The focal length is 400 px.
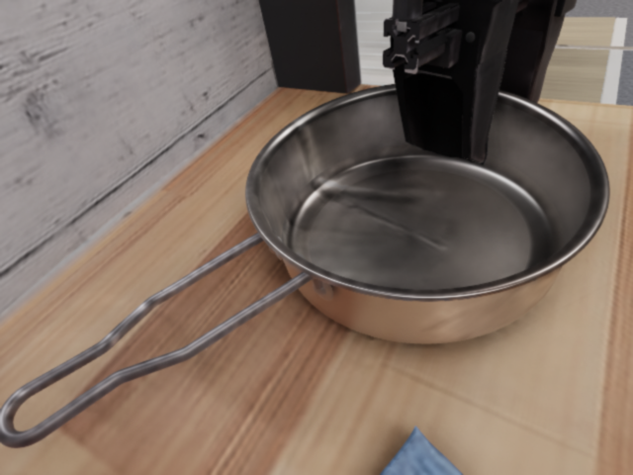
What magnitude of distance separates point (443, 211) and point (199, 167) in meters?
0.11

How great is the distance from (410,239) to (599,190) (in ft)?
0.17

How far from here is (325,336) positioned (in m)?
0.11

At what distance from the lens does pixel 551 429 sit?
87 millimetres

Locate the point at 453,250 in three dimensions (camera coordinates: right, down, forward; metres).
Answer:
(0.043, 0.004, 0.126)

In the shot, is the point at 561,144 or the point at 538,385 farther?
the point at 561,144

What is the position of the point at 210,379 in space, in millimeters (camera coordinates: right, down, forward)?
(-29, 38, 109)

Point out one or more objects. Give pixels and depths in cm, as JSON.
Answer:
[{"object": "silver metal pan", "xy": [461, 256], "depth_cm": 12.4}]

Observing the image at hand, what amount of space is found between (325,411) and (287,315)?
0.102ft

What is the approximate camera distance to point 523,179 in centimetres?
13.8

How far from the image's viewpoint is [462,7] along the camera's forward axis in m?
0.09

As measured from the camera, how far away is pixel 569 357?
0.321 feet

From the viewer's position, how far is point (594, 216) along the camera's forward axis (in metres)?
0.09

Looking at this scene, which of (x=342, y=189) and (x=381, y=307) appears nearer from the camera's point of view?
(x=381, y=307)

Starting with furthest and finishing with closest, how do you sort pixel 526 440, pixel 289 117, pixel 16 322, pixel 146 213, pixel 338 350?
pixel 289 117
pixel 146 213
pixel 16 322
pixel 338 350
pixel 526 440

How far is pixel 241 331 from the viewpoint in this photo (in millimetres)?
119

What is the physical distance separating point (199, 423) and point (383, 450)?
0.05m

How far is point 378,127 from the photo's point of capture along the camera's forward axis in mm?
155
